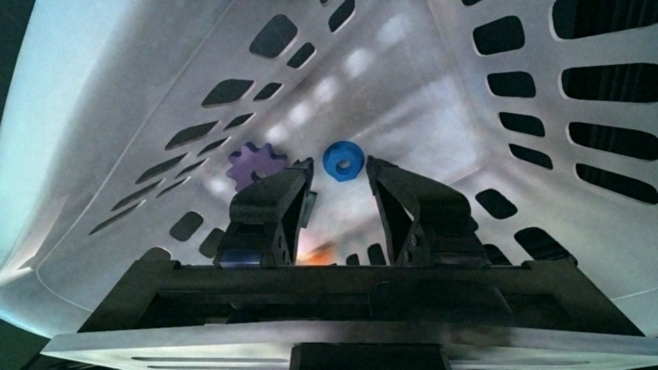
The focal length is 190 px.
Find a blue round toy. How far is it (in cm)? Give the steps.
Pixel: (342, 149)
Edges: (327, 148), (359, 172)
Span in the image = sqrt((359 - 327)**2 + (172 - 148)**2) = 40 px
Physical span ~ 3.1 cm
Depth = focal length * physical span / span in the image = 190 * 3.1 / 40 = 14.7 cm
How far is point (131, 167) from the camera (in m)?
0.063
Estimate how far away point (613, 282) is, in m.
0.088
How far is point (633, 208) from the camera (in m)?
0.085
